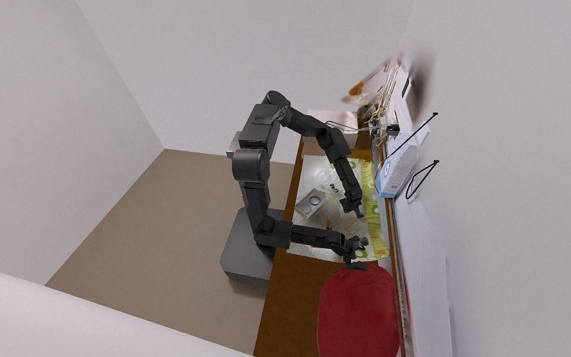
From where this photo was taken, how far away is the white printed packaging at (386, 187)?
1.14 m

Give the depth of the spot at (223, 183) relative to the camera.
2.44 m

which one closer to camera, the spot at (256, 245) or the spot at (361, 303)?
The spot at (361, 303)

